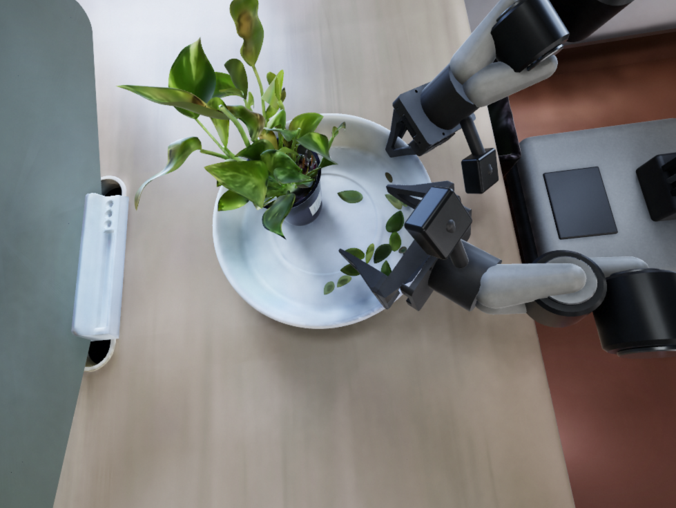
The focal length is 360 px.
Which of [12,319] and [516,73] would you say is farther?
[12,319]

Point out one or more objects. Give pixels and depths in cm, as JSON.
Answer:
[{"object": "green plant", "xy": [271, 174], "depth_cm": 39.9}]

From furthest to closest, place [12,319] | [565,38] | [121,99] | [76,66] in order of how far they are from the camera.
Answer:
[121,99], [76,66], [12,319], [565,38]

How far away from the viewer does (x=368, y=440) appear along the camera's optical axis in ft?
1.432

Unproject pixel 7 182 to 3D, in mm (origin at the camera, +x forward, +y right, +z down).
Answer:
(408, -377, -81)

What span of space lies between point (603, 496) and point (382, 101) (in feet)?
3.918

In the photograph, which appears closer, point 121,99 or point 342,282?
point 342,282

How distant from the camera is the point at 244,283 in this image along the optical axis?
0.469 metres

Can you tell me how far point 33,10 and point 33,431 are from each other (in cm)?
52.7

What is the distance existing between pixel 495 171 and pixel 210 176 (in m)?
0.407

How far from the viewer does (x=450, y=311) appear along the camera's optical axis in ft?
1.519

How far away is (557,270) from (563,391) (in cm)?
99.2

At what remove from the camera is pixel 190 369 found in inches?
19.03

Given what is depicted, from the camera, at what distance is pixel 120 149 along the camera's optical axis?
1.927ft

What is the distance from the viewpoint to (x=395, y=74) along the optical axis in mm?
562

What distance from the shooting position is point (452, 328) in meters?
0.457

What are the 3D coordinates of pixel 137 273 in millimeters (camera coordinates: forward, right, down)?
(528, -298, 29)

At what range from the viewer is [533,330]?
0.446 metres
